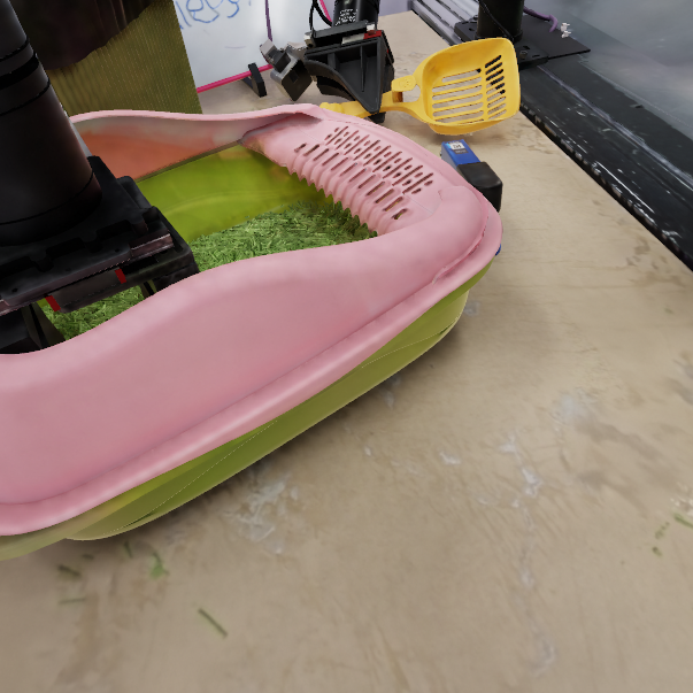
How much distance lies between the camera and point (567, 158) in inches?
19.67

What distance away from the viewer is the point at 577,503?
0.873ft

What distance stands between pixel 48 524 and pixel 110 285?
0.107 metres

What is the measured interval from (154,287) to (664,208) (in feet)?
1.433

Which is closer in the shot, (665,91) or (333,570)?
(333,570)

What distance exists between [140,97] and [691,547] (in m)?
0.518

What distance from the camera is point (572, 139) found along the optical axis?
512 mm

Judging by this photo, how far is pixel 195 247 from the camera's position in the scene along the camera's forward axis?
43.5 centimetres

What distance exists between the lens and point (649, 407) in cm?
30.0

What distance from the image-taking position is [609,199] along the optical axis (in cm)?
44.5

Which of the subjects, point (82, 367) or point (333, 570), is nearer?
point (82, 367)

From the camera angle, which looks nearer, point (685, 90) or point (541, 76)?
point (685, 90)

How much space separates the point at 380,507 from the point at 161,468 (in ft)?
0.423

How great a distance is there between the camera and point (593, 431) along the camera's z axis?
294 millimetres

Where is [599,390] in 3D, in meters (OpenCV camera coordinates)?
(0.169, 0.029, 0.312)

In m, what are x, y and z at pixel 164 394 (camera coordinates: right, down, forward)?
(-0.081, 0.022, 0.209)

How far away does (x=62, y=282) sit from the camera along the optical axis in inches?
7.31
